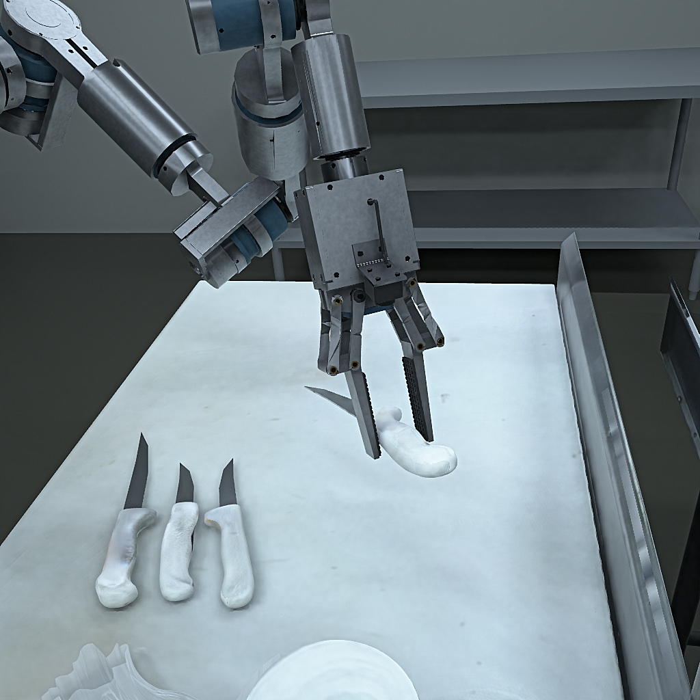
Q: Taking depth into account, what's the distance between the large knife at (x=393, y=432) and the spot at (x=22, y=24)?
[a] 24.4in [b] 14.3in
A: a
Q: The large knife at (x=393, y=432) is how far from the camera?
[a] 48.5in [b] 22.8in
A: b
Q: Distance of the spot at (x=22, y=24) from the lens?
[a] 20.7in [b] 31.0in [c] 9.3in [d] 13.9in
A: b
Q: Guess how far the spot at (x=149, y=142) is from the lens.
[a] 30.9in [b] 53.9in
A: a
